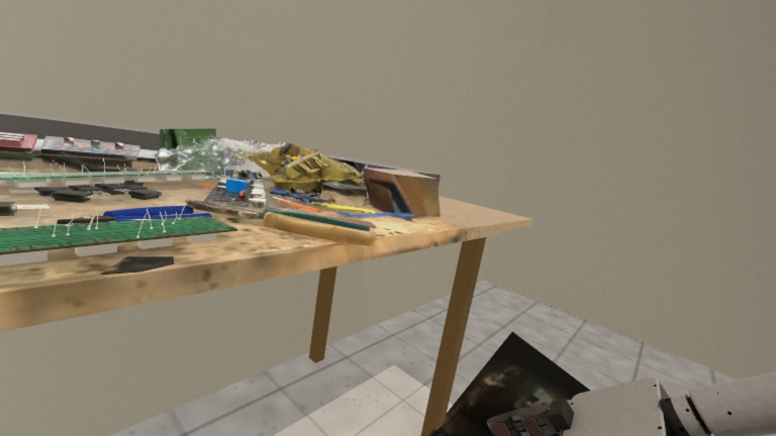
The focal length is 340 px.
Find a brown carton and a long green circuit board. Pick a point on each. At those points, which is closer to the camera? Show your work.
Brown carton: at (421, 192), depth ≈ 54.9 cm
Long green circuit board: at (195, 228), depth ≈ 28.7 cm
Depths: 28.7 < 54.9
Answer: long green circuit board
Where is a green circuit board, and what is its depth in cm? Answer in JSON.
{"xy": [81, 178], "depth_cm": 37.4}
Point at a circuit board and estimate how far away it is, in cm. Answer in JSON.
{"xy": [122, 149], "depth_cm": 54.2}
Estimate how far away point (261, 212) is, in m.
0.371
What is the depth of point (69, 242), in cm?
21.7
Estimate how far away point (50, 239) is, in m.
0.217
